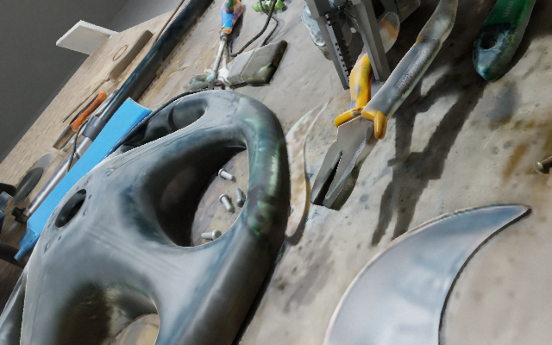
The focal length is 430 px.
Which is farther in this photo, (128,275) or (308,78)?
(308,78)

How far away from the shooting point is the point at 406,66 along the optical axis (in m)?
0.271

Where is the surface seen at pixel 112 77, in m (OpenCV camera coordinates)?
(-0.361, -0.211, 0.957)

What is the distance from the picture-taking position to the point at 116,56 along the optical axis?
43.99 inches

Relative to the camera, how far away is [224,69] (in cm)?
56.7

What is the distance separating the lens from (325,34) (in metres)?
0.303

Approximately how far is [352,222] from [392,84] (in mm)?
98

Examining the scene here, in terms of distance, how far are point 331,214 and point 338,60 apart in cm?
11.1

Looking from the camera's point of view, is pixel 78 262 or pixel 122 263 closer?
pixel 122 263

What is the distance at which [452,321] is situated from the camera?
222mm

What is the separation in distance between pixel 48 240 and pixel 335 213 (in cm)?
28.0

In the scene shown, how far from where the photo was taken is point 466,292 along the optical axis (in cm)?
22.6

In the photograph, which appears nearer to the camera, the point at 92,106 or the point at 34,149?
the point at 92,106

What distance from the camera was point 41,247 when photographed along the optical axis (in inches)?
16.29

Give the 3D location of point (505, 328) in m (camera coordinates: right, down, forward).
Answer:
(0.109, 0.074, 0.205)

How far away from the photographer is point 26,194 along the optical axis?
0.879 metres

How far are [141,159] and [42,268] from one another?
0.437 feet
